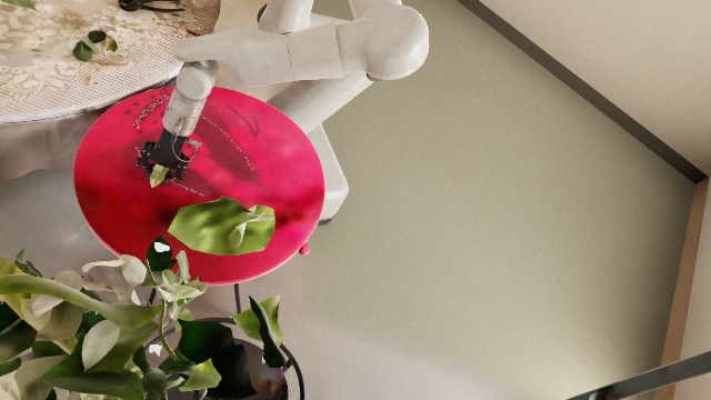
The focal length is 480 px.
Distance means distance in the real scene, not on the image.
distance from the spot at pixel (x=489, y=339) to the spot at pixel (x=118, y=177) is roughly one hundred sixty-five centimetres
The spot at pixel (x=202, y=81) is at a depth of seventy-nine centimetres.
The spot at pixel (x=344, y=217) has a depth from the camera of two hundred fifteen centimetres.
As far as I can tell, the spot at pixel (x=489, y=339) is two hundred seven centimetres from the camera.
The distance from the camera to the spot at pixel (x=196, y=261) is ninety-three centimetres.
The z-distance from the camera to the spot at pixel (x=237, y=168) is one hundred nine centimetres.
The spot at pixel (x=283, y=237) appears at a camera distance of one hundred three centimetres.
